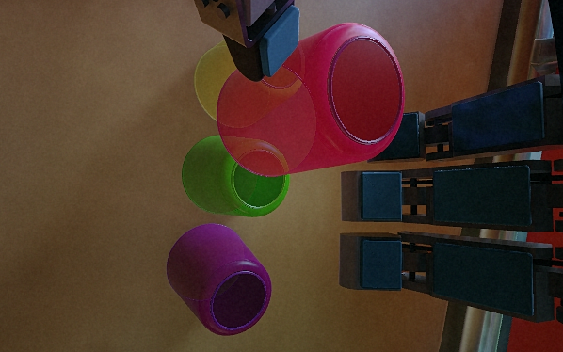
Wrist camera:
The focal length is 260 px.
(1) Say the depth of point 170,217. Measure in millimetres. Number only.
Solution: 238
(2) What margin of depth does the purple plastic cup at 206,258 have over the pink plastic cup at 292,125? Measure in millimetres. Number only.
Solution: 83
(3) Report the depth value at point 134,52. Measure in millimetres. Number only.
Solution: 221
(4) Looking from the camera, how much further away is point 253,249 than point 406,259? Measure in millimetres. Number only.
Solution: 156
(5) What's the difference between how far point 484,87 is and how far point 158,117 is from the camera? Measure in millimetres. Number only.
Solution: 283
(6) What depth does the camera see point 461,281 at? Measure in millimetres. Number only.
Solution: 105
